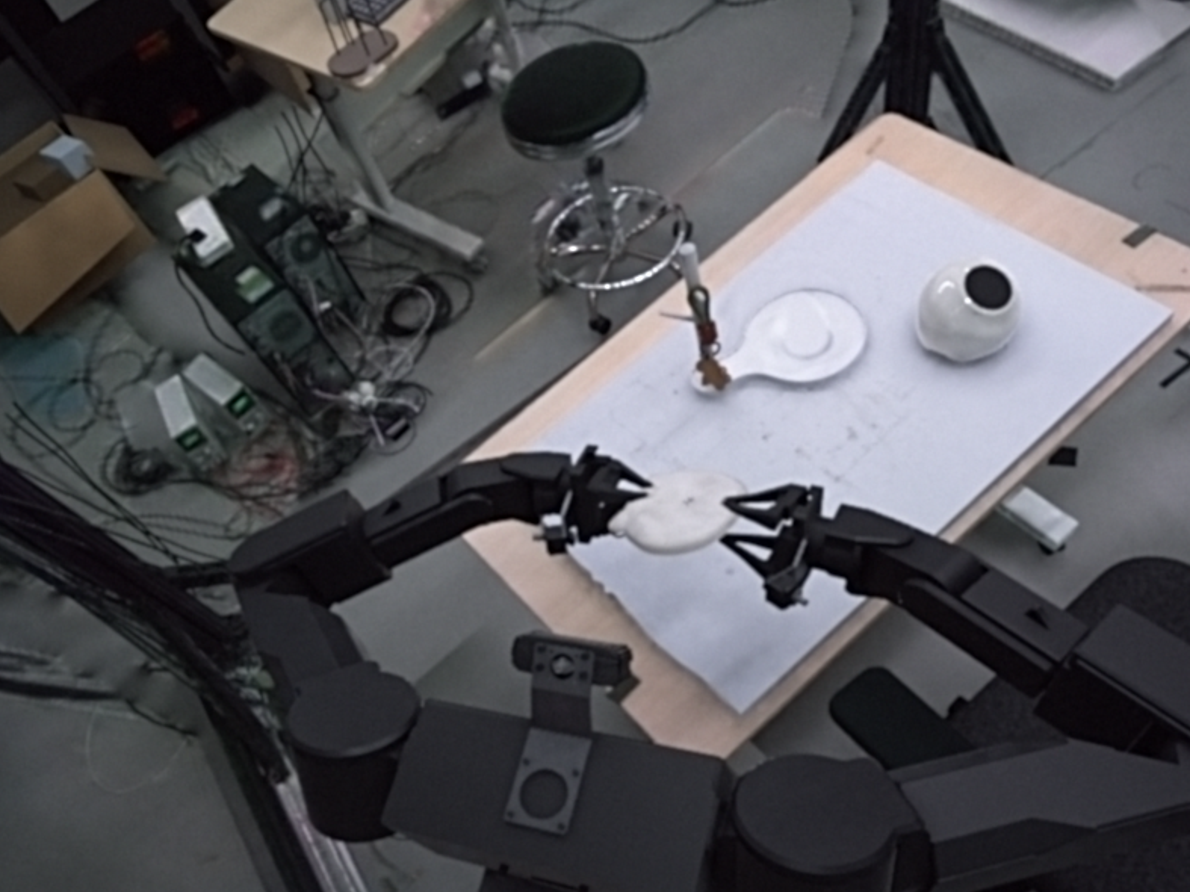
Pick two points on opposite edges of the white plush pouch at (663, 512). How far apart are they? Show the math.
Physical size ≈ 12.8 cm
Edges: (618, 512), (733, 512)
Apparent size = 733 - 618 = 115 px
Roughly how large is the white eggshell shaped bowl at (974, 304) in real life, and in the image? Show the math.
Physical size ≈ 13.1 cm
Edges: (949, 356), (988, 260)
Apparent size = √((988 - 949)² + (356 - 260)²) = 104 px
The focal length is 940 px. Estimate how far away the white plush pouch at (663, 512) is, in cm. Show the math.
Distance from the camera = focal length · physical size / apparent size = 940 · 12.8 / 115 = 104.6 cm
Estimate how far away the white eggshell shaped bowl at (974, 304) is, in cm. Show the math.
Distance from the camera = focal length · physical size / apparent size = 940 · 13.1 / 104 = 118.4 cm
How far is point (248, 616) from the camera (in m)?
1.048
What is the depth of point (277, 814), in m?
1.844
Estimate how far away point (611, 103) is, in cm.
188.0
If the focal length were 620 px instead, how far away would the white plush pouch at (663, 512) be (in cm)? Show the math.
Distance from the camera = focal length · physical size / apparent size = 620 · 12.8 / 115 = 69.0 cm
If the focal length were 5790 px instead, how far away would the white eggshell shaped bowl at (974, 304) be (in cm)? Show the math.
Distance from the camera = focal length · physical size / apparent size = 5790 · 13.1 / 104 = 729.3 cm
